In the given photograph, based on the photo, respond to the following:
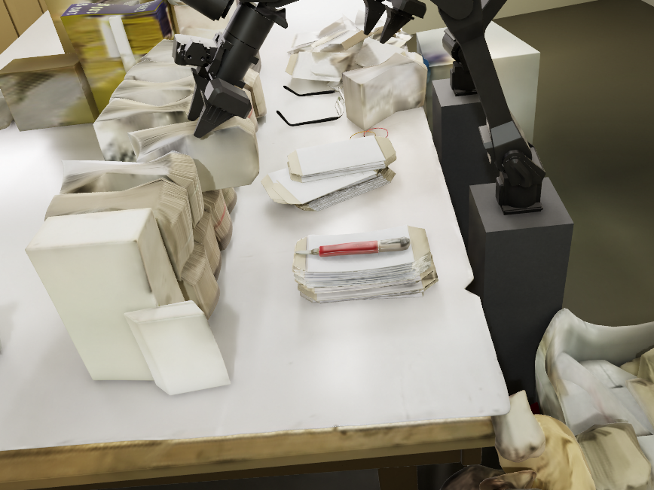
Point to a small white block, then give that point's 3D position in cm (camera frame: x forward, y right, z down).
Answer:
(191,365), at (80.8, -17.2, 15.3)

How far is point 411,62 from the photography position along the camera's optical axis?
133.7 centimetres

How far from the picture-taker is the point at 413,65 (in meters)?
1.333

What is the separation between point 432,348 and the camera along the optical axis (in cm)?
84.9

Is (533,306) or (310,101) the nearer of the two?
(533,306)

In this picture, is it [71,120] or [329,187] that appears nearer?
[329,187]

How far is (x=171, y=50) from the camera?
1.262 meters

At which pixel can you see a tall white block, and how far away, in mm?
(93, 260), 738 mm

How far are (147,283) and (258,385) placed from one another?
0.662 feet

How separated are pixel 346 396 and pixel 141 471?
26.2cm

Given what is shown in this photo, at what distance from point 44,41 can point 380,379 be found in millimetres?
1833

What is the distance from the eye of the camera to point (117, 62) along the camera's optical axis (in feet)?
4.636

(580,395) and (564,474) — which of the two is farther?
(580,395)

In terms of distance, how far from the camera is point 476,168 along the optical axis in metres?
1.492

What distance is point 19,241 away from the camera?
1.169 meters

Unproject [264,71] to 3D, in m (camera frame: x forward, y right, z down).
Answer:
(1.661, -0.163, -0.456)

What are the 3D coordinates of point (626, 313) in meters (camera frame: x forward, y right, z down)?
(2.090, 0.982, 0.224)

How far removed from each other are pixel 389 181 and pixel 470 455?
1.783ft

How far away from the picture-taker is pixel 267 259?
104.0 cm
